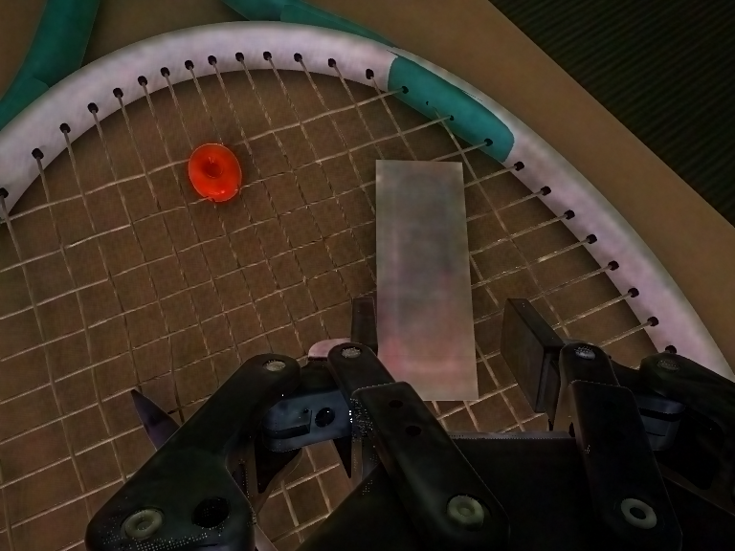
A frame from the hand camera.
**Question:** Estimate how far from the lens the grey rectangular strip @ <415, 231> is. (in m) Reply in plain English.
**Answer:** From the look of it, the grey rectangular strip @ <415, 231> is 0.185 metres from the camera.

**Question:** Which is the far one, the dark pen @ <146, 408> or pixel <580, 550>? Reply in plain English.
**Answer:** Comparing how far the dark pen @ <146, 408> and pixel <580, 550> are from the camera, the farther is the dark pen @ <146, 408>.

**Question:** distance between the grey rectangular strip @ <415, 231> and pixel <451, 187>, in m? Reply in plain English.
**Answer:** A straight line from the grey rectangular strip @ <415, 231> to pixel <451, 187> would be 0.024 metres long.

**Question:** Which is the more faraway one, pixel <274, 97> or pixel <492, 330>? Reply in plain English.
**Answer:** Seen from the camera, of pixel <274, 97> and pixel <492, 330> the further one is pixel <274, 97>.

